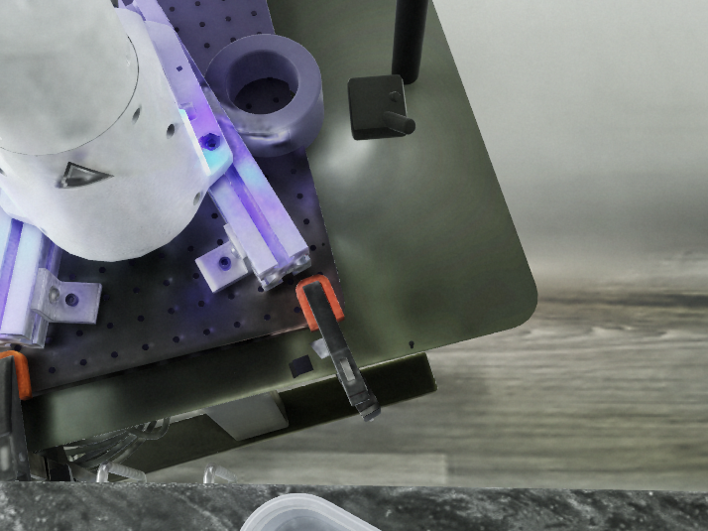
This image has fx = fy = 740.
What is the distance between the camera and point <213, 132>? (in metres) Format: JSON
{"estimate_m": 0.60}
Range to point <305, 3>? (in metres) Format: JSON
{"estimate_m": 0.73}
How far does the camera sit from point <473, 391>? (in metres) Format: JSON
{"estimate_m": 1.33}
